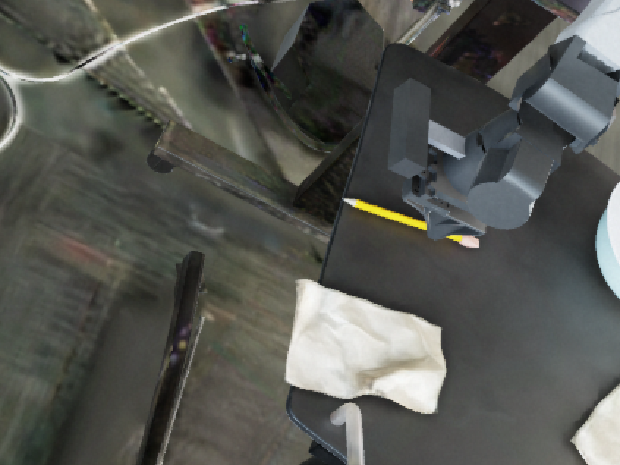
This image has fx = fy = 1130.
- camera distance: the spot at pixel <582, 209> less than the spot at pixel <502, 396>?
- No.
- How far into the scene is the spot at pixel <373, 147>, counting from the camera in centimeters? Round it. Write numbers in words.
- One hundred twenty-two centimetres.
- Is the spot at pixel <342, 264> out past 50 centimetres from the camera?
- Yes.
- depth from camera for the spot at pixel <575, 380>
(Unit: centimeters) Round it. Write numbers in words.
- One hundred twenty-one centimetres.
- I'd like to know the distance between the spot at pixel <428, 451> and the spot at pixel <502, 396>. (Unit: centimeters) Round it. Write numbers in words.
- Eleven centimetres.
